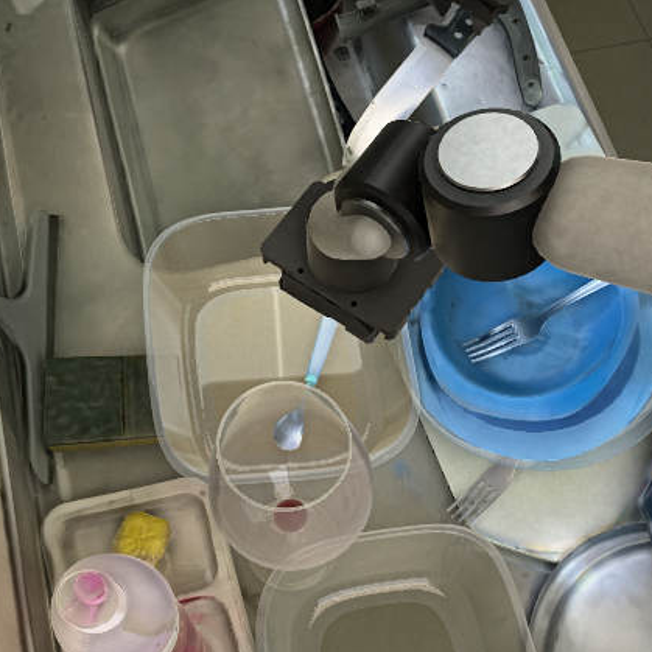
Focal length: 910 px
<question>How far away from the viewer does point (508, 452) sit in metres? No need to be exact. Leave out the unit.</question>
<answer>0.67</answer>
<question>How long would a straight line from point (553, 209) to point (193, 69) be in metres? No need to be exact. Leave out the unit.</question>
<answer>0.70</answer>
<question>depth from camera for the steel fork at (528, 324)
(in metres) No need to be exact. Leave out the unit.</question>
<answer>0.73</answer>
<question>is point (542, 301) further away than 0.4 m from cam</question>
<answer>Yep</answer>
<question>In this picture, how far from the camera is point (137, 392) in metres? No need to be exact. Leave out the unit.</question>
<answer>0.73</answer>
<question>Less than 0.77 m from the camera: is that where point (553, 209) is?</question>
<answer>Yep</answer>
